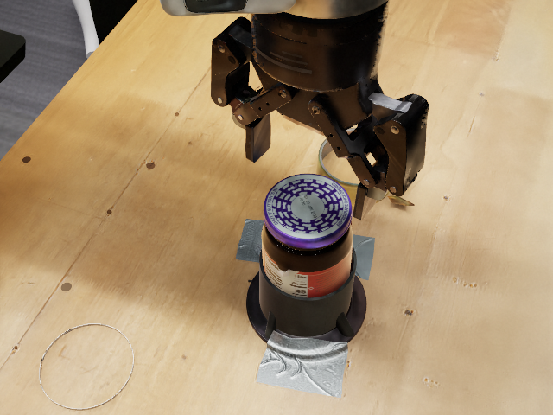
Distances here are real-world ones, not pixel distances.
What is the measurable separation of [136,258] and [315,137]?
231 mm

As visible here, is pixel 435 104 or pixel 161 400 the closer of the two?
pixel 161 400

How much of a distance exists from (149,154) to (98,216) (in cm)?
9.1

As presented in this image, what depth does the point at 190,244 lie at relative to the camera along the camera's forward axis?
0.692 m

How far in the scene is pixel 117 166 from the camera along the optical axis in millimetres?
757

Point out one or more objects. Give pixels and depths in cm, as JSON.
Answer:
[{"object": "black holder", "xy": [271, 303], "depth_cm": 59.9}]

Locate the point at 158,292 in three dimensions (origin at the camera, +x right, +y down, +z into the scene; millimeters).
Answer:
(-106, 77, 659)

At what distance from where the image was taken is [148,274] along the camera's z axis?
672 mm

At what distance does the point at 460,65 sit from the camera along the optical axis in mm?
844

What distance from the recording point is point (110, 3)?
1318 mm

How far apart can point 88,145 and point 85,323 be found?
21.8 centimetres

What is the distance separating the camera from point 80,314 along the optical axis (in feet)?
2.122

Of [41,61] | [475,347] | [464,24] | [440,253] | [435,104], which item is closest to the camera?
[475,347]

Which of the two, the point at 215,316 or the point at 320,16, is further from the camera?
the point at 215,316

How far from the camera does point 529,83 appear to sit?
82.2 centimetres

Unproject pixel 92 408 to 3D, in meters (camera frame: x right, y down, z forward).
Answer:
(-0.148, 0.162, 0.590)

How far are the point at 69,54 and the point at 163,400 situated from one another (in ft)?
5.972

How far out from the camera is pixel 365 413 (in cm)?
58.3
